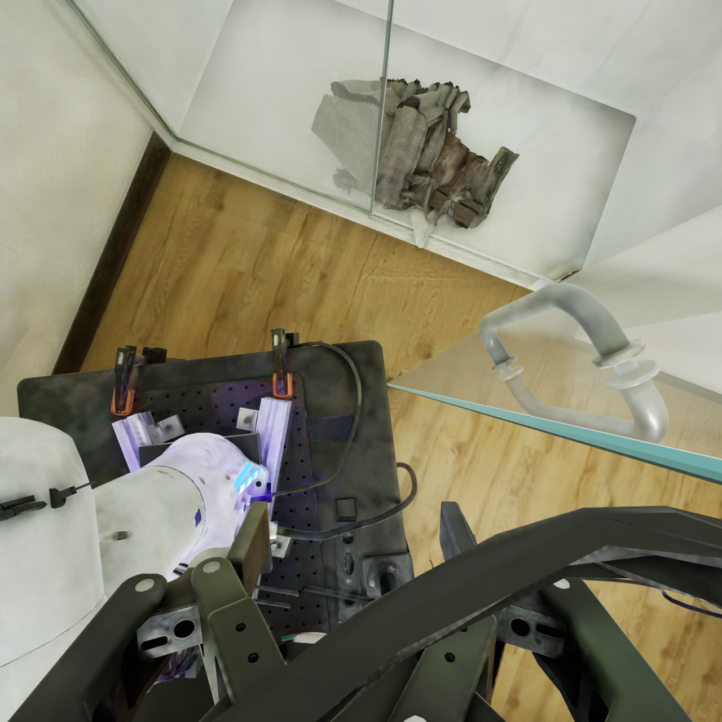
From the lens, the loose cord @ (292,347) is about 26.0 inches away.
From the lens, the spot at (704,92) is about 43.5 inches away.
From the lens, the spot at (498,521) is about 54.3 inches away.
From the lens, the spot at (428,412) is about 54.7 inches away.
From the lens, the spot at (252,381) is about 24.9 inches away.
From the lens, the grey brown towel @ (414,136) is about 47.1 inches away.
